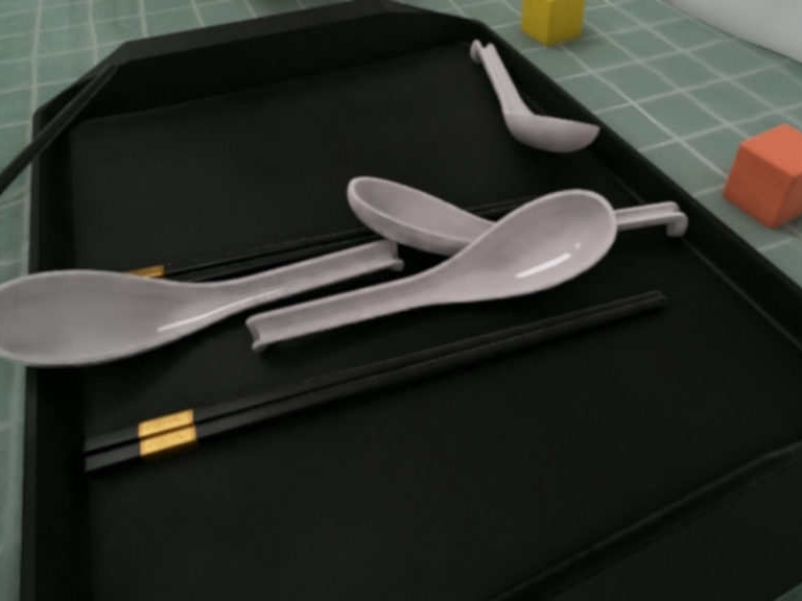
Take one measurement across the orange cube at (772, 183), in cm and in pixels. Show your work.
Physical size ≈ 4.6 cm
Edge pixels: (753, 218), (800, 132)
Apparent size = sqrt((800 - 753)^2 + (218 - 132)^2) = 98 px
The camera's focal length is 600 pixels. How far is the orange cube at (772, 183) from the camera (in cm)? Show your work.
Depth = focal length * physical size / apparent size = 600 * 4.6 / 98 = 28.2 cm
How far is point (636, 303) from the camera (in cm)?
25.5
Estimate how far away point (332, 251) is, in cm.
27.6
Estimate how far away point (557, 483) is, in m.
0.203
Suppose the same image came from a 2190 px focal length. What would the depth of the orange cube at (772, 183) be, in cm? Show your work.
Depth = focal length * physical size / apparent size = 2190 * 4.6 / 98 = 102.8 cm
